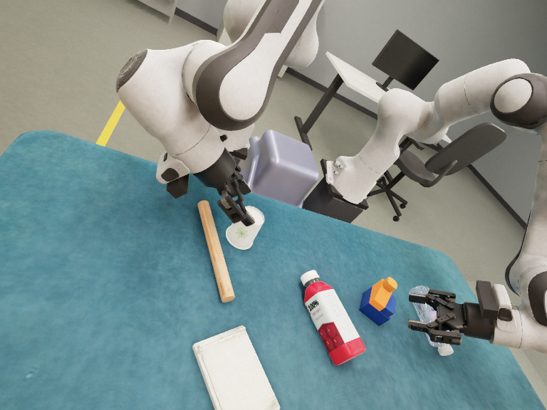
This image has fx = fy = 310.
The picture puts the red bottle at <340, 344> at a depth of 60cm.
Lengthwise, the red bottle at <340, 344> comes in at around 18cm.
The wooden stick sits 61cm from the camera.
